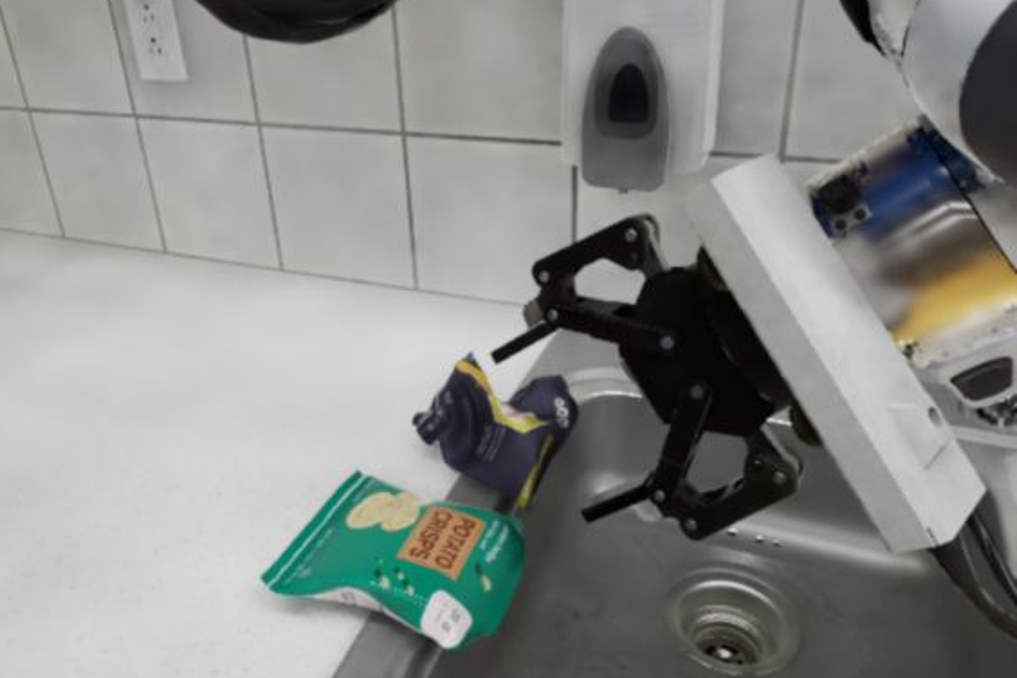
[request] The wall-mounted dispenser at pixel 626,125: how wide in cm? Number only.
[reply] 7.6
[request] Can you estimate how long the wall-mounted dispenser at pixel 626,125 is in cm? Number only.
[reply] 14.8
[request] How far from the camera would you say the wall-mounted dispenser at pixel 626,125 is in cm? Number only.
[reply] 72.7
